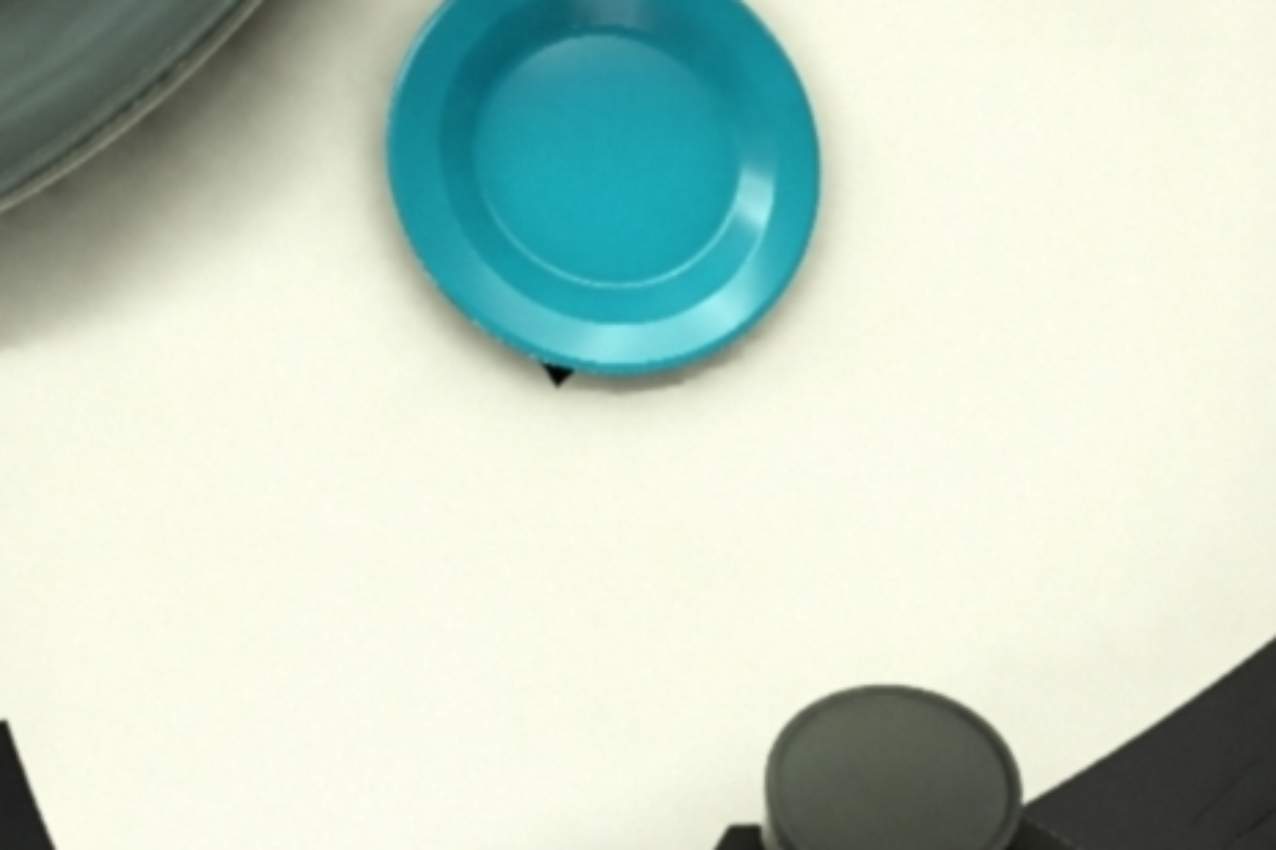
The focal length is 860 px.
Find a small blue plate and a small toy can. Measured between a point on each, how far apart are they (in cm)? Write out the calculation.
Small blue plate: at (625, 78), depth ≈ 19.3 cm
Small toy can: at (925, 832), depth ≈ 7.5 cm
Difference across the image ≈ 11.6 cm
Depth difference = 19.3 − 7.5 = 11.8 cm
Total distance = √(difference across the image² + depth difference²) = √(11.6² + 11.8²) = 16.5 cm
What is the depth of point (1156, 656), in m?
0.24
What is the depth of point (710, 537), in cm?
19.4
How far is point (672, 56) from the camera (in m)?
0.20
